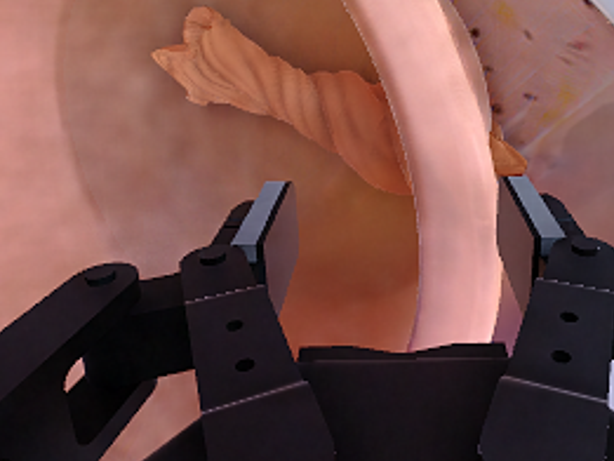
### distance camera the spot at pixel [271, 337]
Use mm. Leave out the unit.
84

### Is it the case that the spot at pixel [504, 12] lies farther from the camera than the spot at pixel [535, 224]?
Yes.

### Which one is deeper in the image, the spot at pixel [34, 95] or the spot at pixel [50, 417]?
spot at pixel [34, 95]

### Which of the spot at pixel [514, 99] or the spot at pixel [62, 321] is the shorter distance from the camera?
spot at pixel [62, 321]

### How far does the spot at pixel [34, 95] sit from the spot at pixel [504, 12]? Use mm. Leave out the unit.
274

